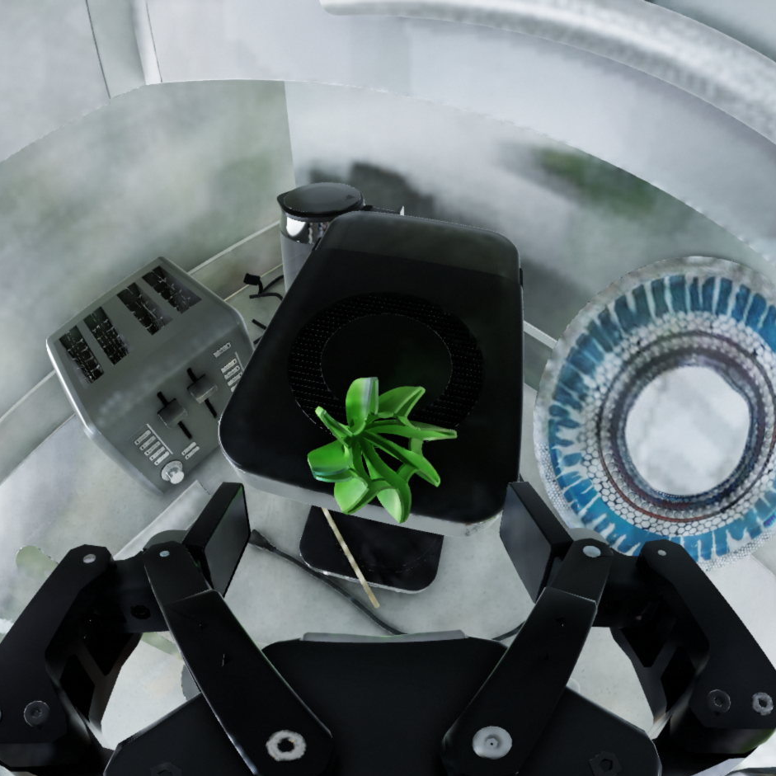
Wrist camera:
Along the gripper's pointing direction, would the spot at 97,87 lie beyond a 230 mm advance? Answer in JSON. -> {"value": false}
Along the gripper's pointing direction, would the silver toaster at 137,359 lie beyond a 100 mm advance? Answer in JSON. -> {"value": true}
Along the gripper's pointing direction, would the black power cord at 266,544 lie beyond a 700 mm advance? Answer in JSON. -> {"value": false}
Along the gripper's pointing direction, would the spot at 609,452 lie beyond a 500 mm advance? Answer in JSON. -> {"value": false}
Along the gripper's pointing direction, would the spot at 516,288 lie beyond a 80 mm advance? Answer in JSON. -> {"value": true}
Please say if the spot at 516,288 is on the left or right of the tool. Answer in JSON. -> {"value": "right"}
